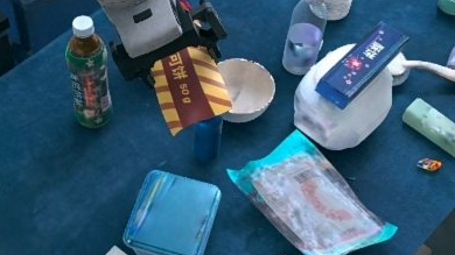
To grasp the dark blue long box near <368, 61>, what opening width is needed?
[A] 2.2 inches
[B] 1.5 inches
[A] 2.2 inches
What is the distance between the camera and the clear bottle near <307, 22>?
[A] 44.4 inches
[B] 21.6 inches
[A] 44.4 inches
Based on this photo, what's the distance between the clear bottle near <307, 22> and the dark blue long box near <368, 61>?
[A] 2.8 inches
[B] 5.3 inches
[B] 5.3 inches
